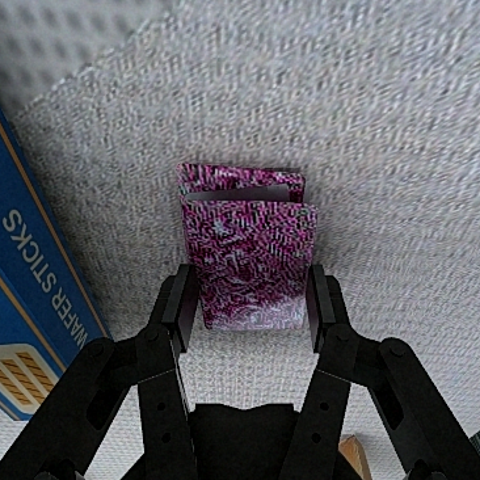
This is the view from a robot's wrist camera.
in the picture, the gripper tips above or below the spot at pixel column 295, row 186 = below
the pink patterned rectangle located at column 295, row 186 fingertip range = 0.051 m
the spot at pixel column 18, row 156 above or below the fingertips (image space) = above
